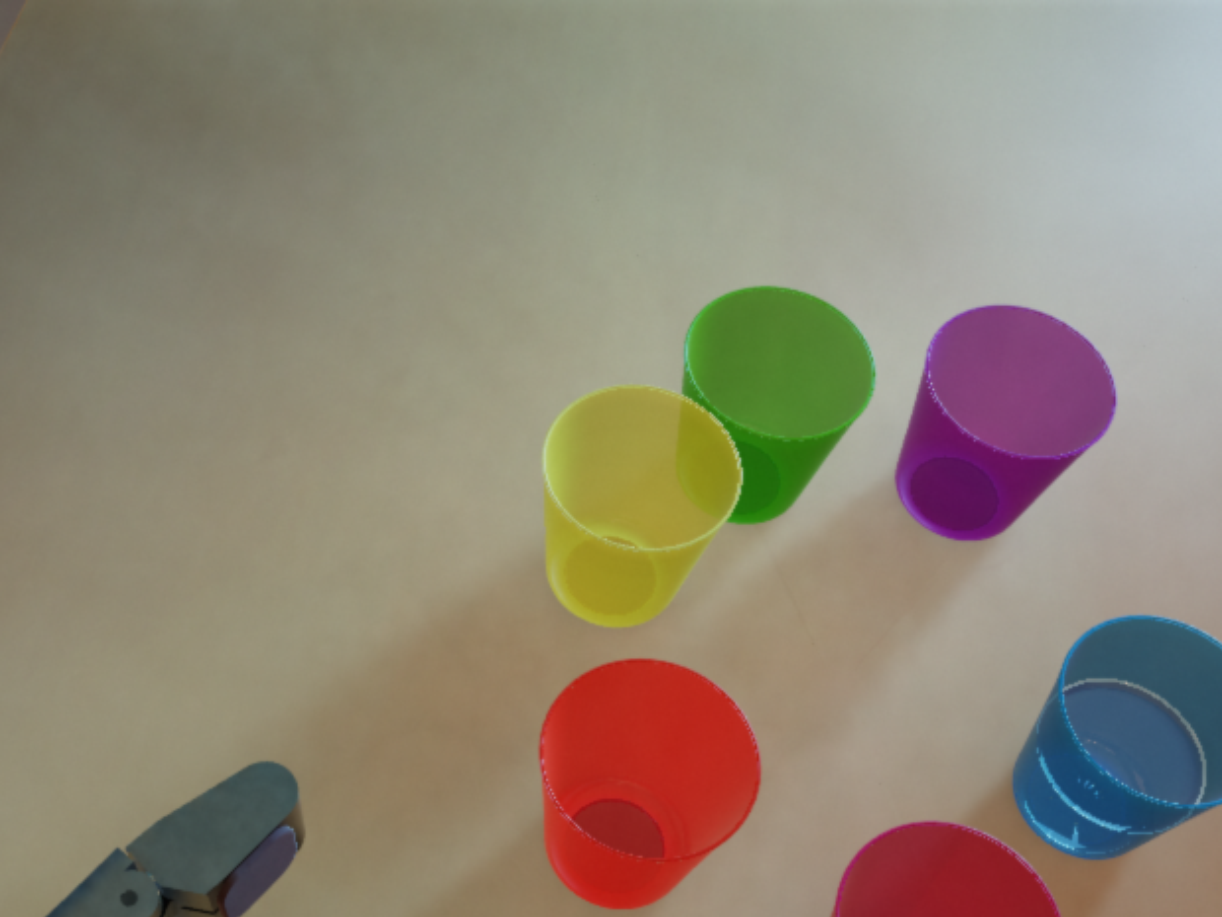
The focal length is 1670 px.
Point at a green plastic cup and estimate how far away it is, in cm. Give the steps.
Position in the image: (749, 375)
Opposite edges: (748, 288), (812, 477)
Span in pixels = √((812 - 748)² + (477 - 288)²) = 200 px
Actual span ≈ 8.3 cm
Distance = focal length · actual span / span in pixels = 1670 · 8.3 / 200 = 69.3 cm
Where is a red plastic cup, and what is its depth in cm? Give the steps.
Position in the image: (617, 734)
Opposite edges: (649, 658), (649, 905)
Span in pixels = 905 - 658 = 247 px
Actual span ≈ 9.4 cm
Distance = focal length · actual span / span in pixels = 1670 · 9.4 / 247 = 63.6 cm
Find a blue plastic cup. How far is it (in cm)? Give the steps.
Position in the image: (1193, 748)
Opposite edges: (1083, 635), (1178, 826)
Span in pixels = √((1178 - 1083)² + (826 - 635)²) = 213 px
Actual span ≈ 7.8 cm
Distance = focal length · actual span / span in pixels = 1670 · 7.8 / 213 = 61.2 cm
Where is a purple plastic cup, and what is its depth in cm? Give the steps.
Position in the image: (996, 401)
Opposite edges: (900, 502), (1073, 329)
Span in pixels = √((1073 - 900)² + (502 - 329)²) = 245 px
Actual span ≈ 10.1 cm
Distance = focal length · actual span / span in pixels = 1670 · 10.1 / 245 = 68.8 cm
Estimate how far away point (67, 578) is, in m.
0.702
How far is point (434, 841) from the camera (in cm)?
65.5
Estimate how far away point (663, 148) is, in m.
0.846
